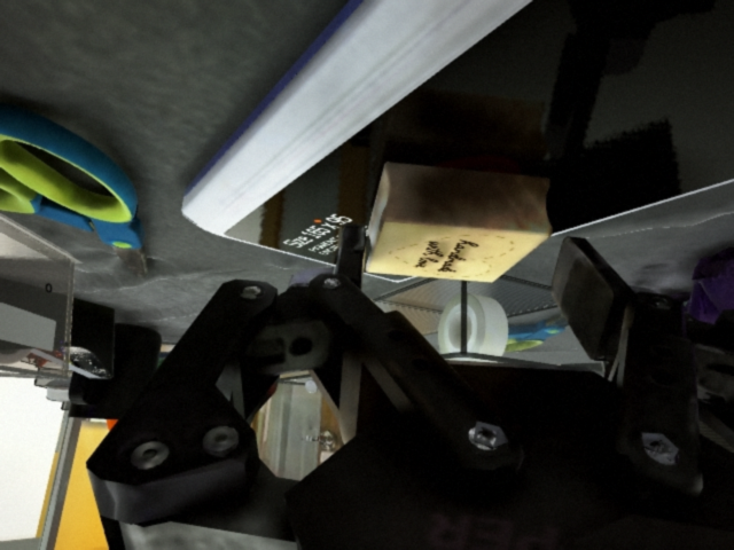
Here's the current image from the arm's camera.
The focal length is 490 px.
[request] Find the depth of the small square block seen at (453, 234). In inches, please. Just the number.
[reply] 5.6
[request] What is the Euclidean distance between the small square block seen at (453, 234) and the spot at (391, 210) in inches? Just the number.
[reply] 0.8
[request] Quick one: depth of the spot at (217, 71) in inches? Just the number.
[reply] 5.6
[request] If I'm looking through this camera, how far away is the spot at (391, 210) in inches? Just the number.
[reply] 5.4
